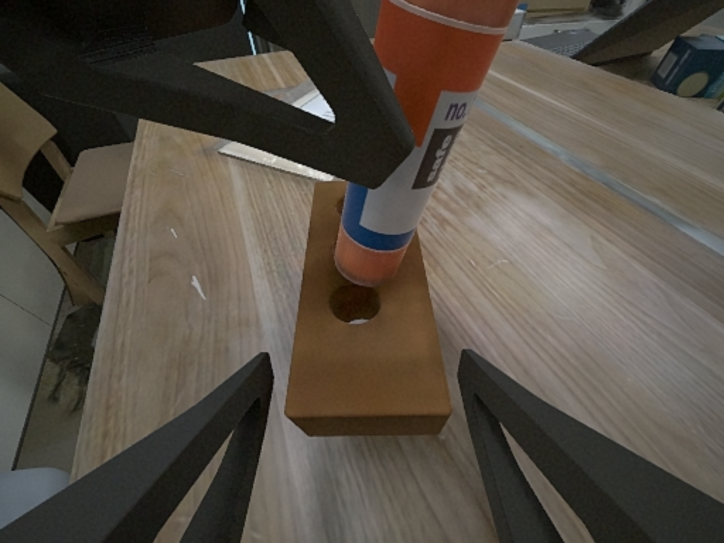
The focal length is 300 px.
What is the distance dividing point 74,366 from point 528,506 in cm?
148.4

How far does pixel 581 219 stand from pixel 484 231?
0.091 metres

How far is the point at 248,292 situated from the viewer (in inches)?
8.97

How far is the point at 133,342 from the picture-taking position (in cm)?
20.3

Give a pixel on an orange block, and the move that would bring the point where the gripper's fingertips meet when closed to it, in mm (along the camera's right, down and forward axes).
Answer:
(376,389), offset (3, 3, -16)

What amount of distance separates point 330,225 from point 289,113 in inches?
3.07

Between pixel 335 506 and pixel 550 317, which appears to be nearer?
pixel 335 506

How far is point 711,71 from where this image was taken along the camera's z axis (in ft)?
1.774

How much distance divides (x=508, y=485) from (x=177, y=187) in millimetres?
366

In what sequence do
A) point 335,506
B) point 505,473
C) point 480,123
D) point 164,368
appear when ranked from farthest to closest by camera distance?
point 480,123 > point 164,368 > point 335,506 > point 505,473

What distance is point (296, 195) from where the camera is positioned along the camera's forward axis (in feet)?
0.997

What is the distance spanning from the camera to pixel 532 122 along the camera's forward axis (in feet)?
1.289

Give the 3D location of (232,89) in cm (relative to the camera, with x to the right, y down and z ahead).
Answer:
(-2.7, -3.8, 6.3)

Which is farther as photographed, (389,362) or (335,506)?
(335,506)

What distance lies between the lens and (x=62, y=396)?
1.043 m

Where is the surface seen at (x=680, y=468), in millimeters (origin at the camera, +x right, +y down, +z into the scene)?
(160, 99, 150)

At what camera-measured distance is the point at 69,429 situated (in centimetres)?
97.5

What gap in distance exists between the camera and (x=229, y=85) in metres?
0.063
